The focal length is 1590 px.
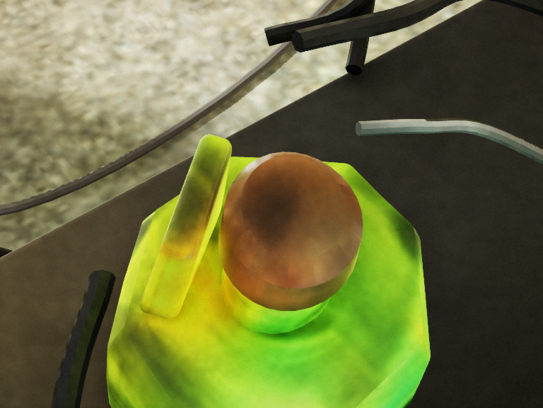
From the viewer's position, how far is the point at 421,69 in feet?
1.793

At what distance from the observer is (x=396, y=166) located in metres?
0.520

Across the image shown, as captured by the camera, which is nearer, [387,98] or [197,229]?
[197,229]

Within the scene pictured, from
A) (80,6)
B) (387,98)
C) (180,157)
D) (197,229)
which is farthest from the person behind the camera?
(80,6)

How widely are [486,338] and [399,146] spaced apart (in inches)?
3.03

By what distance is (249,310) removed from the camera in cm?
39.6

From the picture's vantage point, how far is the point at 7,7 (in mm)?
1561

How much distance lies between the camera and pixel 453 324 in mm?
484

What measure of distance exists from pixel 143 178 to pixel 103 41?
0.567 feet

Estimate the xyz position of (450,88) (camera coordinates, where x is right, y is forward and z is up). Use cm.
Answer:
(6.1, 54.2, 3.9)

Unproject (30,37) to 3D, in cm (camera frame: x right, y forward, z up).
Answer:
(-23.3, 154.0, 16.1)

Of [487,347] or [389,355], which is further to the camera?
[487,347]

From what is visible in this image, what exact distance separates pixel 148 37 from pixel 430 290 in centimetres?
109.1

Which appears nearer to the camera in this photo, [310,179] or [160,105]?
[310,179]

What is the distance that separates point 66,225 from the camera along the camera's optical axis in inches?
19.47

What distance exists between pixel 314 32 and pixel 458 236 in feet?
0.259

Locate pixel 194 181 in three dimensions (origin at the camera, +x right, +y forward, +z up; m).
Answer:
(-0.019, 0.393, 0.005)

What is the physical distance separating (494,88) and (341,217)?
17.5 cm

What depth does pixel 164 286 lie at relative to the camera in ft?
1.287

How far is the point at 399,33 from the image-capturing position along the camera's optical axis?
158.3 centimetres

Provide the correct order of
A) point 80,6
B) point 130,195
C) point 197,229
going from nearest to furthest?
point 197,229 < point 130,195 < point 80,6

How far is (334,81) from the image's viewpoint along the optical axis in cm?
54.0

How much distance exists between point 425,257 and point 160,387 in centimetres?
13.3
